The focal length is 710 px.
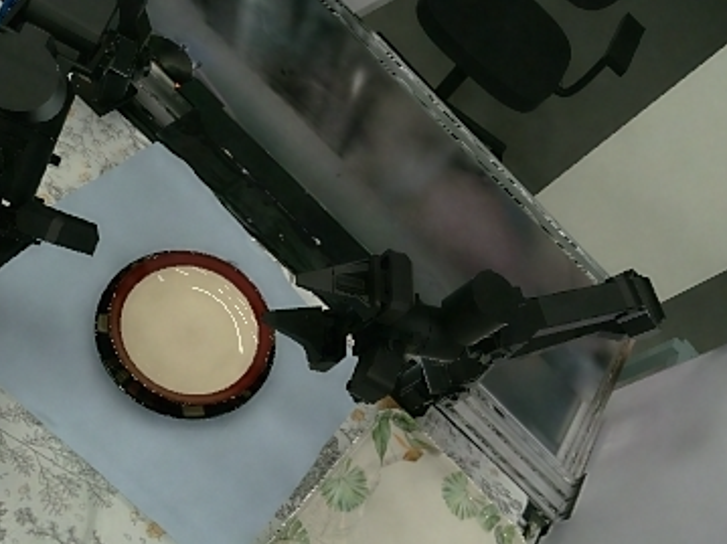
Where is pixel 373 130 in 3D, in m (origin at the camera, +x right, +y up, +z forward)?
(0.019, 0.247, 1.251)

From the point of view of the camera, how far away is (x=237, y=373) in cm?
89.6

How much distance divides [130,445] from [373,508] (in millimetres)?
322

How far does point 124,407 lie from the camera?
83.9 cm

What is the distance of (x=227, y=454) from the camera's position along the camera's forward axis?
34.32 inches

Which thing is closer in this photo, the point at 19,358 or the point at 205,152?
the point at 19,358

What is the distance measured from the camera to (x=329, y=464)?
3.048 ft

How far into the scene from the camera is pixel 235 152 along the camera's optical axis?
3.555ft

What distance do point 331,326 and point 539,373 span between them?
0.55 meters

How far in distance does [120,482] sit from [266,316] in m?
0.27

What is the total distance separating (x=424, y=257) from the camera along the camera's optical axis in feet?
3.86

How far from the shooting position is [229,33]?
3.905 ft

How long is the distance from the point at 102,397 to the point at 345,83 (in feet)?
2.31

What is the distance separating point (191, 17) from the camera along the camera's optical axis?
1.17 m

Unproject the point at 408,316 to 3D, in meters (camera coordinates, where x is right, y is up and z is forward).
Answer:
(0.046, -0.046, 0.712)

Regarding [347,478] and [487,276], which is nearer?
[487,276]

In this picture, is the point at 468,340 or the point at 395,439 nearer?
the point at 468,340
